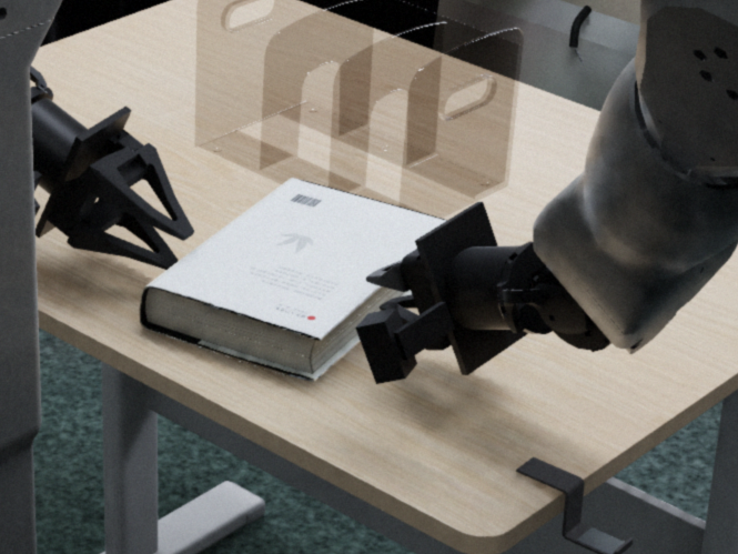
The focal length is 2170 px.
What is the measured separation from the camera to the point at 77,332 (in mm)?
1598

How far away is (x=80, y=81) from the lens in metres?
1.988

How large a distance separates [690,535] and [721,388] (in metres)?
0.299

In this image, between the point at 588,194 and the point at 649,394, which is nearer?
the point at 588,194

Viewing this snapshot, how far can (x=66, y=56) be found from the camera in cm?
203.8

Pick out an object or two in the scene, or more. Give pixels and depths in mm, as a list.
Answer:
- transparent book stand (432, 110): 1708 mm

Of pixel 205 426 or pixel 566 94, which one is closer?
pixel 205 426

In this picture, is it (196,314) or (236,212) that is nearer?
(196,314)

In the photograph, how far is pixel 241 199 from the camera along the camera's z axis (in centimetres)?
179.4

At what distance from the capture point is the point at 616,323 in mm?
1296

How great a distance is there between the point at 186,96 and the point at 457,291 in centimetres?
57.1

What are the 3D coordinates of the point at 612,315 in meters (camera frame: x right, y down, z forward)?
(0.145, 0.023, 1.293)

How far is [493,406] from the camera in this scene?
1528 mm

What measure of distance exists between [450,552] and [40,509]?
25.17 inches

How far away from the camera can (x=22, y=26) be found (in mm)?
1306

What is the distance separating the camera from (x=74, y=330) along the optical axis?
159.9cm

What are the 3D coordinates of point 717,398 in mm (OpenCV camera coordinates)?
(252, 88, 1571)

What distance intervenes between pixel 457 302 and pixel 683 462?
4.006 feet
